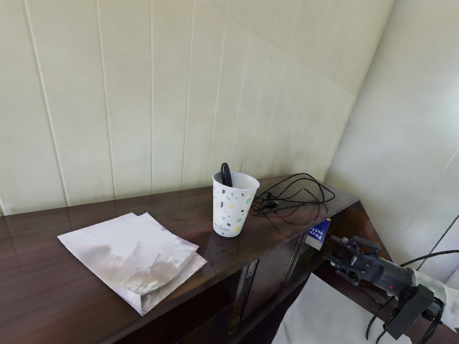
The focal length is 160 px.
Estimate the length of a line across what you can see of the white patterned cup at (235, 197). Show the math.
Physical size ≈ 12.9 cm
Opposite edges: (235, 172), (235, 235)
Size in pixels = 235 − 172 = 63 px
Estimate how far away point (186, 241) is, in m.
0.279
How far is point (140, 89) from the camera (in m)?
0.337
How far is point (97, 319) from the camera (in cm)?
16.6
